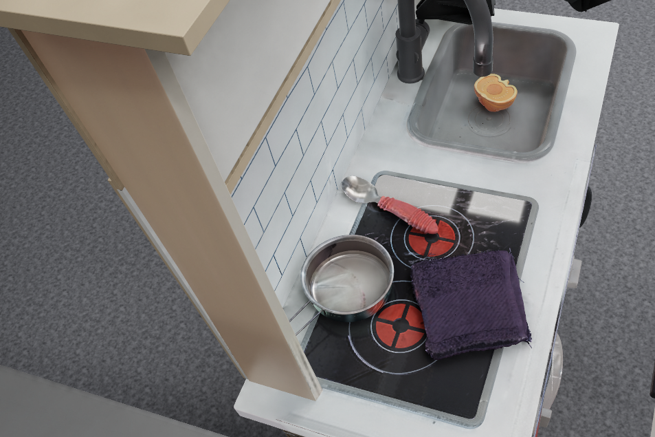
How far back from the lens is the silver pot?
about 69.5 cm

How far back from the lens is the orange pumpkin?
about 87.6 cm

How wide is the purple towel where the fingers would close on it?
about 10.4 cm

